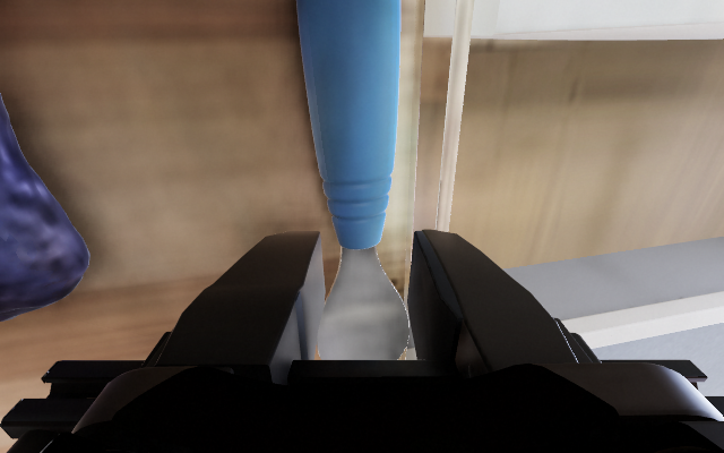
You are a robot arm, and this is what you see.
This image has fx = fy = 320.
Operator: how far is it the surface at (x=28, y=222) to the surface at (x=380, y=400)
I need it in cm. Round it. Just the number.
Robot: 9
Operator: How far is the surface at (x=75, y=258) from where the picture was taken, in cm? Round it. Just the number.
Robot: 8
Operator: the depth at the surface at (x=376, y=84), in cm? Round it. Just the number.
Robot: 7
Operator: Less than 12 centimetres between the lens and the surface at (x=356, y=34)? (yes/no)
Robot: Yes
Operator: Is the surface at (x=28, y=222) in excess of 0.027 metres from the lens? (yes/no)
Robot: Yes
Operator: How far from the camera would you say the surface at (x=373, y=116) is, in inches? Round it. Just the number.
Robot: 3
